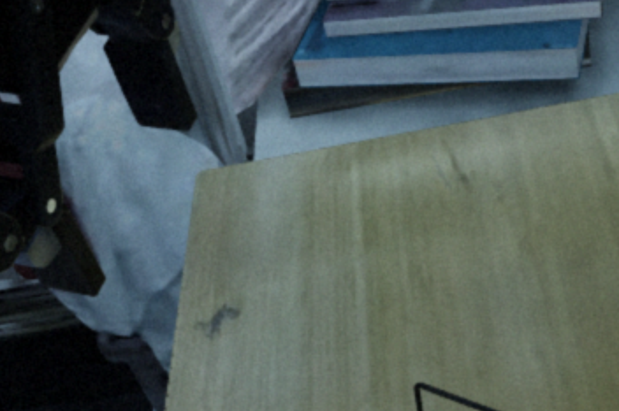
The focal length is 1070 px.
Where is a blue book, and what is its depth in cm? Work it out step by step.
Location: (505, 58)
Endpoints: (301, 42), (585, 42)
Size in the image = 585 - 301 = 284 px
True size ≈ 28.0 cm
Distance from the camera = focal length * true size / size in the image = 1070 * 28.0 / 284 = 105.5 cm
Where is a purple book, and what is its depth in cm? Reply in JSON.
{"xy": [444, 11], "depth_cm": 103.0}
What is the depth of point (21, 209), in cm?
28.9
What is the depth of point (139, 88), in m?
0.36
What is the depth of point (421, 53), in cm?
101.9
